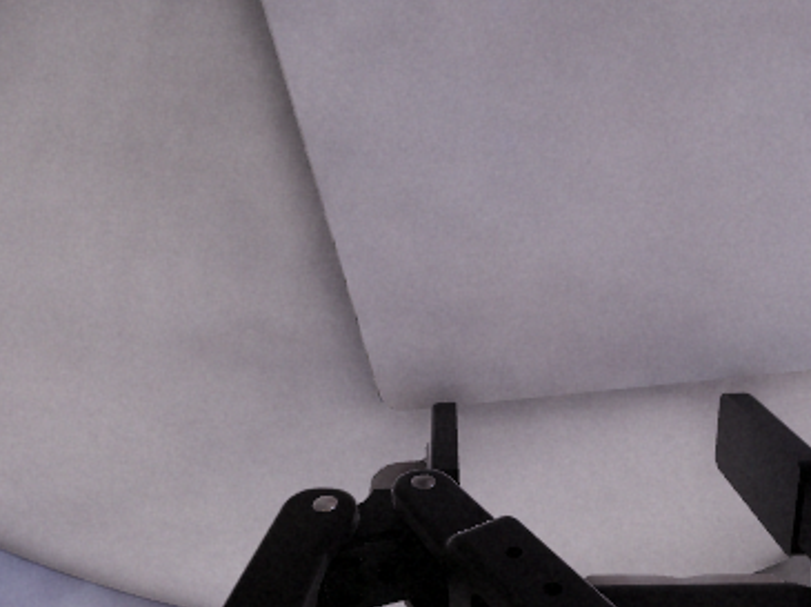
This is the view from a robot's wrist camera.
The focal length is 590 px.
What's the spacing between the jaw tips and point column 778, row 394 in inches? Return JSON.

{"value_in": 2.3}

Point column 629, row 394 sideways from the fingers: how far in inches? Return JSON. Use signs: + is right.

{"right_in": 0.6}

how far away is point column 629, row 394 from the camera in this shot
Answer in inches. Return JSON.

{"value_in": 6.8}

